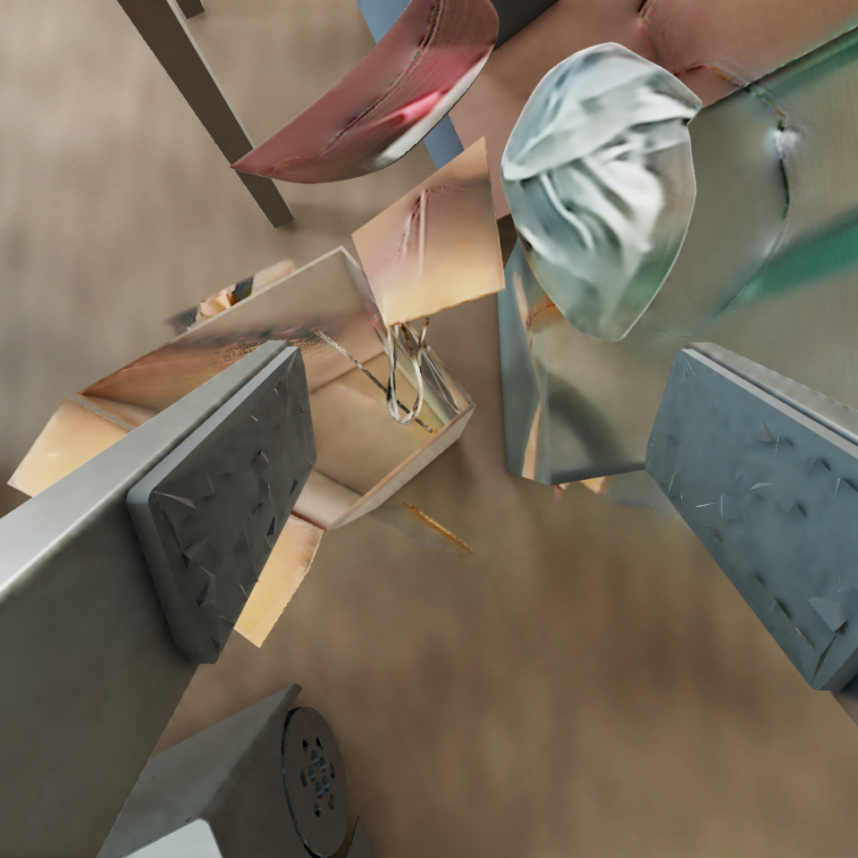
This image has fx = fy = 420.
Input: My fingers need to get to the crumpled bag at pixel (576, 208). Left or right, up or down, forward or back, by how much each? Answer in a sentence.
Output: The fingertips need to go 9.2 cm to the right, 3.0 cm up and 29.2 cm forward.
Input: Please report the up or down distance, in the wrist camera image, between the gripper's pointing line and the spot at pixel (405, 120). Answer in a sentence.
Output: Move 8.5 cm up.
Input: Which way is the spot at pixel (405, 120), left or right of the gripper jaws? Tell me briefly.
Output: Going by the photo, left.
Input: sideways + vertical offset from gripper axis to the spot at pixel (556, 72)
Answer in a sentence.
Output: Jog 7.7 cm to the right and 12.4 cm up.
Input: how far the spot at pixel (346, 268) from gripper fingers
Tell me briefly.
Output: roughly 44.6 cm
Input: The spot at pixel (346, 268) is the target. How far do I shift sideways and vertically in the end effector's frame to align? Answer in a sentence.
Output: To center the spot at pixel (346, 268) on the tool axis, the gripper moves 11.8 cm to the left and 3.1 cm down.
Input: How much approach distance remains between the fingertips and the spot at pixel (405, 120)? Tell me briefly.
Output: 28.8 cm in the pointing direction.
